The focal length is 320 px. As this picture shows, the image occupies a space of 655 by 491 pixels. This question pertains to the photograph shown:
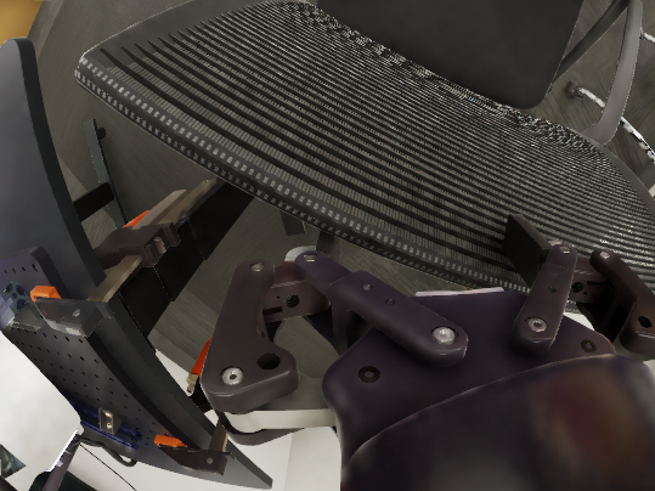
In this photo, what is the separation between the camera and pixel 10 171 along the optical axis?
0.16 metres

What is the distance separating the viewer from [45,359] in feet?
0.90

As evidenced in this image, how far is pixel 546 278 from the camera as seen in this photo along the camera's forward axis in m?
0.08

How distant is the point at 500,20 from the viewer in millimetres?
402

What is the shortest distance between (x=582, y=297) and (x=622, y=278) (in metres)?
0.02

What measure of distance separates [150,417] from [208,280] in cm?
114.9

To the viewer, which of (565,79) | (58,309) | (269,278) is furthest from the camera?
(565,79)

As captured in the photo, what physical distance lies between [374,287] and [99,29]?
1506mm

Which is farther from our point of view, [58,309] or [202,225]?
[202,225]

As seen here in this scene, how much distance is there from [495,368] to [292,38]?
221 mm

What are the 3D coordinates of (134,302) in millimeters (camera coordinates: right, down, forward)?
(-231, 72, 338)

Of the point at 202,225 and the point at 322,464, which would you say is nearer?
the point at 202,225

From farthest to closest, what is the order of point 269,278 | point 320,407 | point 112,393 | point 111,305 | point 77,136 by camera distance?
1. point 77,136
2. point 112,393
3. point 111,305
4. point 269,278
5. point 320,407

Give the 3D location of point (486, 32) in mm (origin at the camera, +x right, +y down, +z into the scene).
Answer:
(266, -365, 419)

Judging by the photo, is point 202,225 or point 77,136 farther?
point 77,136

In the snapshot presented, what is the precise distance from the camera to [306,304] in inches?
4.62

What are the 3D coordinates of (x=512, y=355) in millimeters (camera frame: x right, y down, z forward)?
(45, 29, 69)

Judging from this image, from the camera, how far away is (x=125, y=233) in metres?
0.27

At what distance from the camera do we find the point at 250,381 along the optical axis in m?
0.07

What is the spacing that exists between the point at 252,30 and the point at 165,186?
1.18 meters

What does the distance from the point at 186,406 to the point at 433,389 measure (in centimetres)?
30.3

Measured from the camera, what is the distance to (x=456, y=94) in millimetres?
254

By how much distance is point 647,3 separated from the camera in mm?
531
